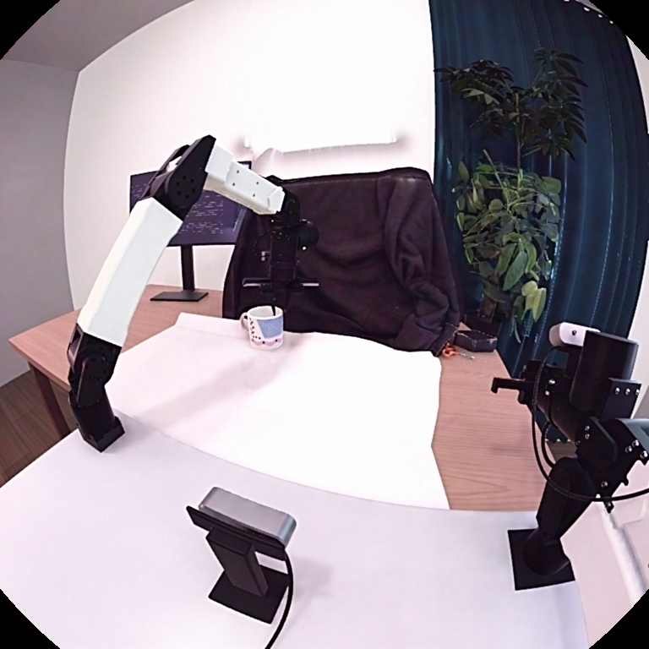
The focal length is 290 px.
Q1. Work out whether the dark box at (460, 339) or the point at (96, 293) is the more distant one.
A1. the dark box at (460, 339)

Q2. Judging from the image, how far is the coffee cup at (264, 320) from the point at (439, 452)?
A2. 44.2 centimeters

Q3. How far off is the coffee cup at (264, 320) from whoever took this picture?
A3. 62.9 centimeters

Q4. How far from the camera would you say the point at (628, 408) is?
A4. 14.4 centimeters

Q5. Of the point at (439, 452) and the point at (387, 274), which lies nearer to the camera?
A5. the point at (439, 452)

